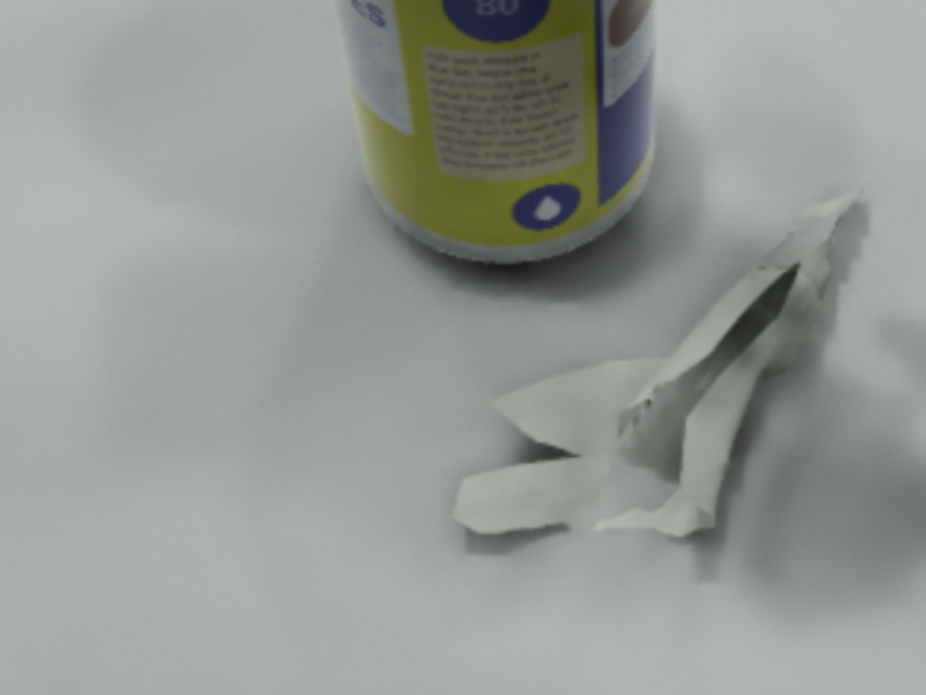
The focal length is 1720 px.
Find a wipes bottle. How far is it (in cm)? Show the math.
Location: (526, 24)
Edges: (337, 25), (656, 10)
Apparent span = √((656 - 337)² + (25 - 10)²) = 319 px
Real span ≈ 10.4 cm
Distance = focal length × real span / apparent span = 1720 × 10.4 / 319 = 56.1 cm
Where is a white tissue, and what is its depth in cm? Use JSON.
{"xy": [751, 326], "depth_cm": 60.8}
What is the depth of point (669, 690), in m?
0.53
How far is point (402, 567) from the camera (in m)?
0.56
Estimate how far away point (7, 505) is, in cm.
56.6
